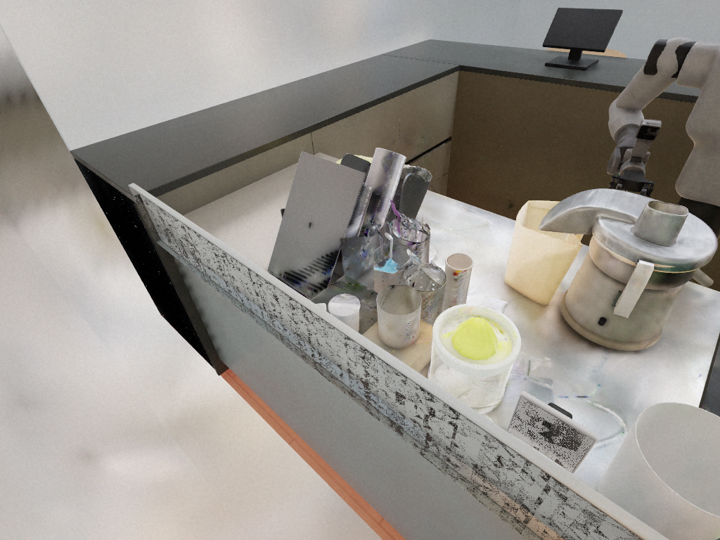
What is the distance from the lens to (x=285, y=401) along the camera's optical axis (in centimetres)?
135.6

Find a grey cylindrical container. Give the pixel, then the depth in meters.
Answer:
(401, 314), 0.854 meters

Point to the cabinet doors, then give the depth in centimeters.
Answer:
[425, 123], 226.0 centimeters

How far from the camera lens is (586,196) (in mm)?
825

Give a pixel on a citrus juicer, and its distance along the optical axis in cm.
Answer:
(461, 341), 68.9 cm

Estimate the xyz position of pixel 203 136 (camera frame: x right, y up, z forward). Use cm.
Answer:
(-64.9, 55.3, 159.9)

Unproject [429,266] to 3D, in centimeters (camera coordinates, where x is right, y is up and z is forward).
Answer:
(15.6, 0.7, 85.8)

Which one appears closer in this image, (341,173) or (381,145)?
(341,173)

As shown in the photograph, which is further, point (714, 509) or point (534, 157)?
point (534, 157)

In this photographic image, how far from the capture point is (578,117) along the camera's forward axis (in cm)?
200.3

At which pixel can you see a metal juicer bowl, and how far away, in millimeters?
(600, 261), 771 millimeters

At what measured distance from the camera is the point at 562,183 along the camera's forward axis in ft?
7.31

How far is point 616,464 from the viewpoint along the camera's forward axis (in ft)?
1.83

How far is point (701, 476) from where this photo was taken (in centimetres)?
56.2

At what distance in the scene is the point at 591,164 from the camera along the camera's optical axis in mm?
2073

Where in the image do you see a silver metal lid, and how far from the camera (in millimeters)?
(638, 230), 716 millimeters

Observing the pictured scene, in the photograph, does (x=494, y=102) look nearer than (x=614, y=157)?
No

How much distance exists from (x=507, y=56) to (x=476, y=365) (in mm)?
2385

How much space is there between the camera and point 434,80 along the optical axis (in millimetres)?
2160

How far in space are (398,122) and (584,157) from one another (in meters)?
1.02

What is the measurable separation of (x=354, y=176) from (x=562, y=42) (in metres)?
1.90

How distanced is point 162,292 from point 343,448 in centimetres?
113.2
